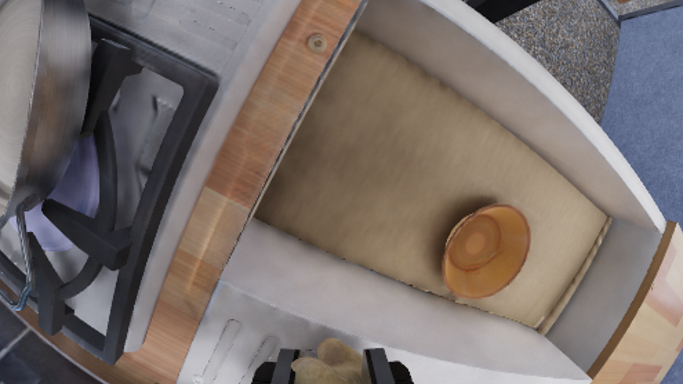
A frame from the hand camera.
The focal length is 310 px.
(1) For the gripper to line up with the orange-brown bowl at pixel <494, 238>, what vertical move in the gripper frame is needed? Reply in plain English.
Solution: I'd say 0.7 centimeters up.
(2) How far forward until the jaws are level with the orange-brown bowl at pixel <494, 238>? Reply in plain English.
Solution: It's 13.8 centimeters.
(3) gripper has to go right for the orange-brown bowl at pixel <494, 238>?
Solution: yes
